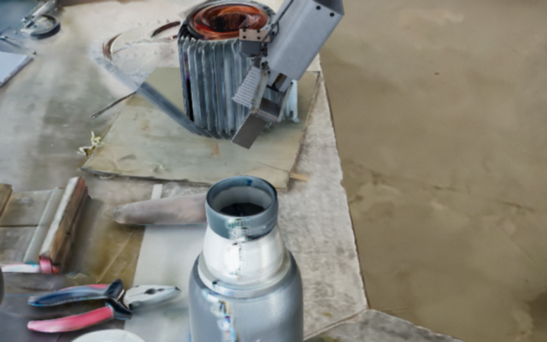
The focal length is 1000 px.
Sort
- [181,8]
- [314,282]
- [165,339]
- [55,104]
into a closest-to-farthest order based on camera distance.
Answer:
[165,339] < [314,282] < [55,104] < [181,8]

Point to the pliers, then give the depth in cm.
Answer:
[155,297], 111.7 cm

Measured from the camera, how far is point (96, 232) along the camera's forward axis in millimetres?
1244

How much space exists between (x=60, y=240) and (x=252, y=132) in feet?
0.89

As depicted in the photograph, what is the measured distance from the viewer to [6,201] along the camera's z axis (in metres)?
1.27

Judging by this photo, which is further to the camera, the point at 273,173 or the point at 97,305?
the point at 273,173

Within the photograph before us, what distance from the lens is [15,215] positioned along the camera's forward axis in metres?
1.26

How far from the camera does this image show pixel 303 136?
4.630 feet

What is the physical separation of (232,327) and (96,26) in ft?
3.40

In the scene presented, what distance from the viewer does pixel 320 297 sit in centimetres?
113.4

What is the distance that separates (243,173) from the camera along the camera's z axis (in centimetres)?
133.3

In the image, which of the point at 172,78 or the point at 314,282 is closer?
the point at 314,282

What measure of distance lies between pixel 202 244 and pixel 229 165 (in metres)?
0.17

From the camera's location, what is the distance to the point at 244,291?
783mm

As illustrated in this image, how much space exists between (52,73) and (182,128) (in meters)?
0.29

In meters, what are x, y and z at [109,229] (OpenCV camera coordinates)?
(-0.204, 0.073, 1.249)

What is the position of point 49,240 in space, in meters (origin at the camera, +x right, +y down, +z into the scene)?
(-0.262, 0.082, 1.178)

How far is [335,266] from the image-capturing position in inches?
46.41
